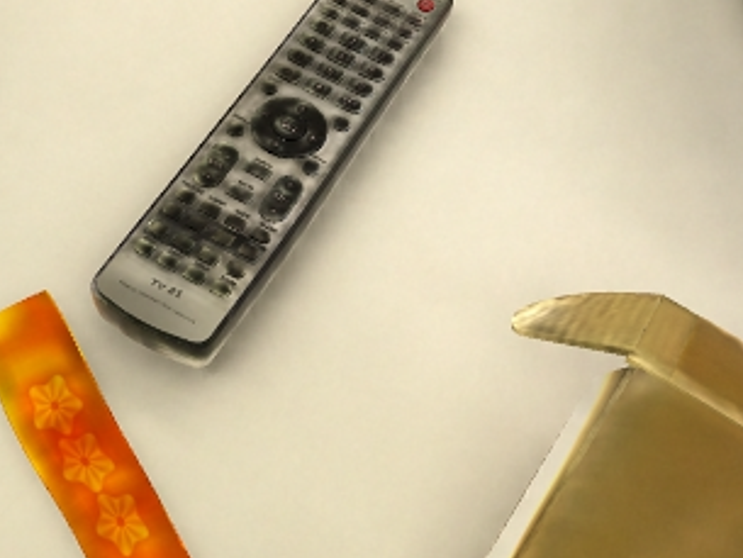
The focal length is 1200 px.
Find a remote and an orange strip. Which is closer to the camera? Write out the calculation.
Remote: pixel (244, 162), depth ~ 45.4 cm
Orange strip: pixel (96, 459), depth ~ 40.2 cm
Depths: 40.2 < 45.4
Answer: orange strip
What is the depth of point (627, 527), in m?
0.314
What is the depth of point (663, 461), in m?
0.312
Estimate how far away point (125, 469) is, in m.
0.403
